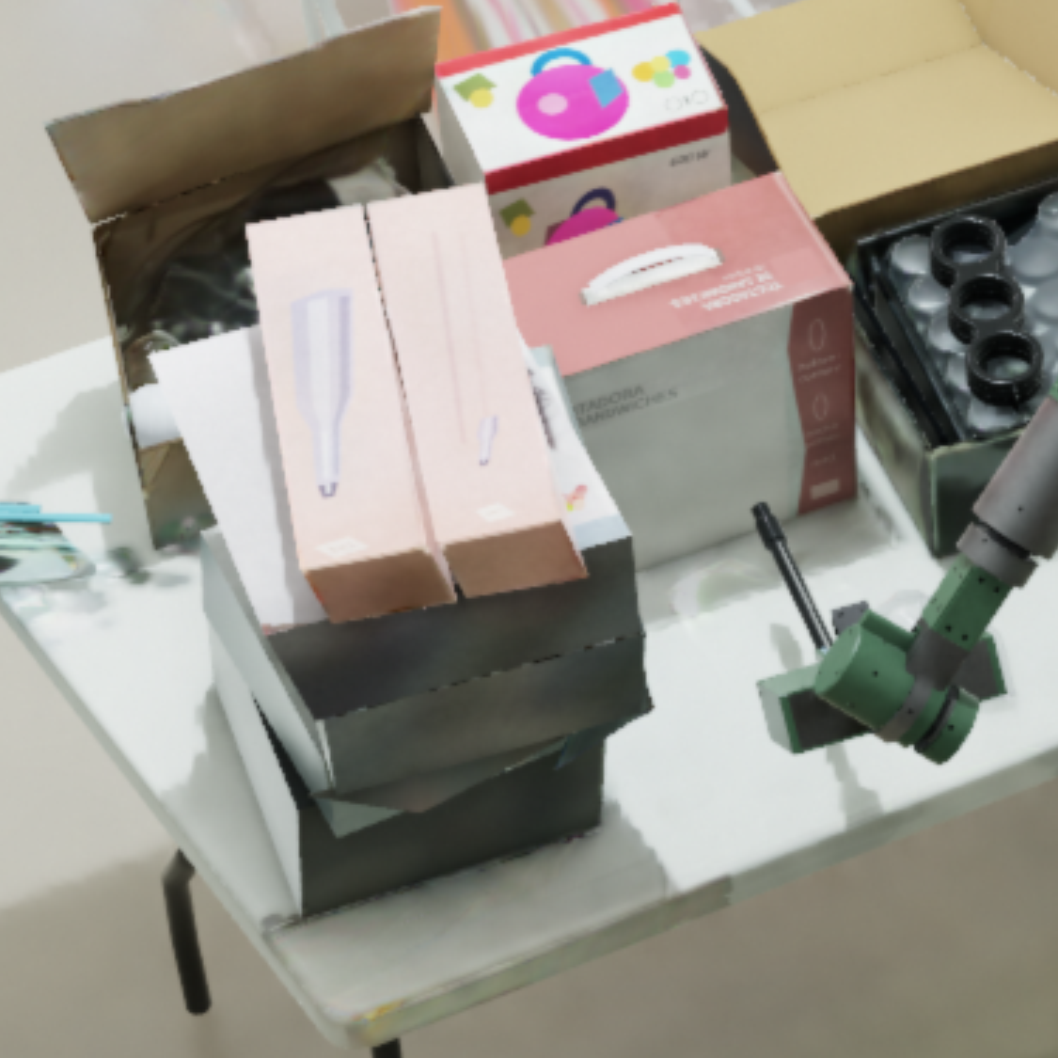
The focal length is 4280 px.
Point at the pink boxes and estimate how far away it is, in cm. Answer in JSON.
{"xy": [492, 509], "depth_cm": 276.2}
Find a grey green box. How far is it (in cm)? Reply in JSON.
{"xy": [399, 768], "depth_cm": 290.2}
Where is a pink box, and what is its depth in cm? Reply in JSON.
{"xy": [334, 475], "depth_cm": 279.8}
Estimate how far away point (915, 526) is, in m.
3.295
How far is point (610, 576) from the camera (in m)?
2.827
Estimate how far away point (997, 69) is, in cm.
357.8
